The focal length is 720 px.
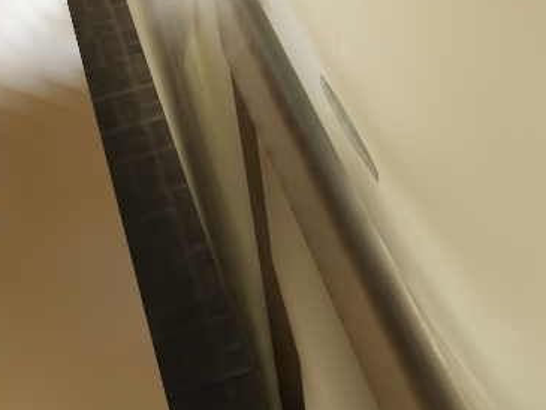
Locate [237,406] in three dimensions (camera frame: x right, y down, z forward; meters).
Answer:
(-0.056, 0.315, 1.138)

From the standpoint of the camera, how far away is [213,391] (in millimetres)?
1155

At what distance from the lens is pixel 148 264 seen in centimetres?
130.8

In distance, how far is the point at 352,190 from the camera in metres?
0.181

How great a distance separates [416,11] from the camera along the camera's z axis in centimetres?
11.2

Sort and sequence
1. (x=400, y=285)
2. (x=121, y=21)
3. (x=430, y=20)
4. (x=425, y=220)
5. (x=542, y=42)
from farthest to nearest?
(x=121, y=21) > (x=400, y=285) > (x=425, y=220) > (x=430, y=20) > (x=542, y=42)

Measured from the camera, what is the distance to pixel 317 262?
0.245 metres

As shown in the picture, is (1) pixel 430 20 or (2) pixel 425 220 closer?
(1) pixel 430 20

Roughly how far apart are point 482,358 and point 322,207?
0.087m

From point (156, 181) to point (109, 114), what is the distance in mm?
226

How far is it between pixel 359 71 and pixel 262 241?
0.281 metres

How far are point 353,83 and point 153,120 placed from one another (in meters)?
1.402

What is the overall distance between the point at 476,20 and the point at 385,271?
83 millimetres

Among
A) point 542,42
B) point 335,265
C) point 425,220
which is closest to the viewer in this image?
point 542,42

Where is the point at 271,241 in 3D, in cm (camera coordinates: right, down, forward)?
(-0.1, 1.9, 38.1)

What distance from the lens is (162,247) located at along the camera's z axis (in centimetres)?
132.7

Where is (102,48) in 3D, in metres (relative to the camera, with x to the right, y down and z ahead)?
(-0.397, -0.364, 1.674)

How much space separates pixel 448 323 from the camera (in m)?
0.143

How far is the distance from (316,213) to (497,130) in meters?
0.125

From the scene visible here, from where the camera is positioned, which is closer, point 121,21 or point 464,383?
point 464,383

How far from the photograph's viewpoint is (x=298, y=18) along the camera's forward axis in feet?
0.603

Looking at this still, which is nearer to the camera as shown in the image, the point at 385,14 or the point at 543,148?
the point at 543,148

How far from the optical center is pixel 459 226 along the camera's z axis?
122 millimetres
